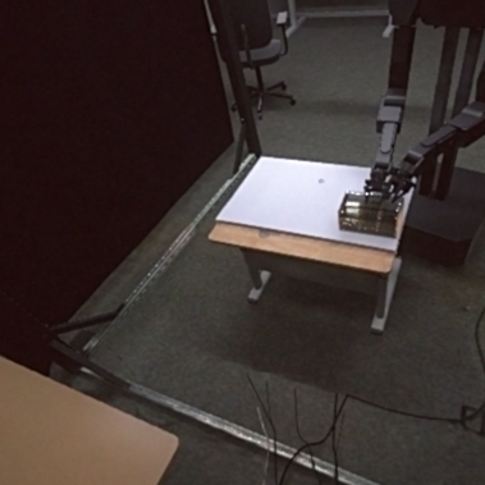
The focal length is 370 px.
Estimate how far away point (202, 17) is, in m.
2.309
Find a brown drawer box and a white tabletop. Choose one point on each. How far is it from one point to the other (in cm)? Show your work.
Brown drawer box: pixel (367, 218), depth ≈ 139.9 cm
White tabletop: pixel (300, 198), depth ≈ 167.1 cm
Difference in the image plane ≈ 28.8 cm
Depth difference = 167.1 − 139.9 = 27.2 cm
Total distance = √(difference in the image plane² + depth difference²) = √(28.8² + 27.2²) = 39.6 cm
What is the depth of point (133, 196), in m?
2.194
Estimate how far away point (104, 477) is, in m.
0.855
